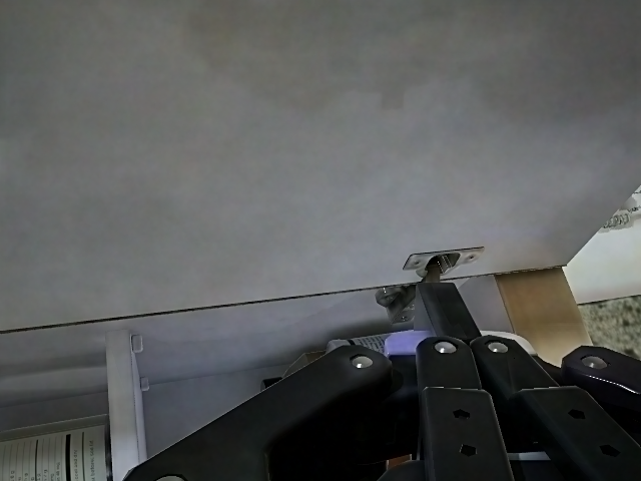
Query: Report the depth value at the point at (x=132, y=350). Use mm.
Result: 465mm
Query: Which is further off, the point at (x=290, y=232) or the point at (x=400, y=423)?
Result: the point at (x=290, y=232)
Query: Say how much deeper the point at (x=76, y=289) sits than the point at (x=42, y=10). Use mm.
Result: 143mm
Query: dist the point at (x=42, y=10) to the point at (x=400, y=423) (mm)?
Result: 189mm
